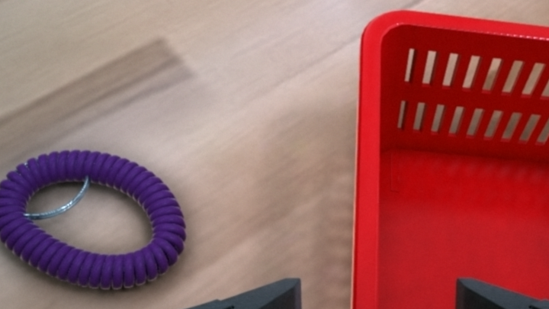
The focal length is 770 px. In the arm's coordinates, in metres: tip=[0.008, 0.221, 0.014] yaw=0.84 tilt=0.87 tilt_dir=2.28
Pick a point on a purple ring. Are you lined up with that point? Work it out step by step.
Purple ring: at (14, 196)
Going straight down, the gripper lands at: (375, 296)
Error right in the picture ≈ -0.104 m
Error up in the picture ≈ 0.046 m
Picture right, in the arm's axes = (cos(yaw), sin(yaw)) = (cos(0.84), sin(0.84)) = (0.667, 0.745)
Picture up, in the arm's axes = (-sin(yaw), cos(yaw)) = (-0.745, 0.667)
Move = error right × picture right + error up × picture up = -0.104 × (0.667, 0.745) + 0.046 × (-0.745, 0.667) = (-0.104, -0.047) m
Goal = tip + move = (0.008, 0.221) + (-0.104, -0.047) = (-0.096, 0.174) m
Length of the move = √((-0.104)² + (-0.047)²) = 0.114 m
Lined up (within 0.02 m)? 0.114 ≥ 0.02, so no
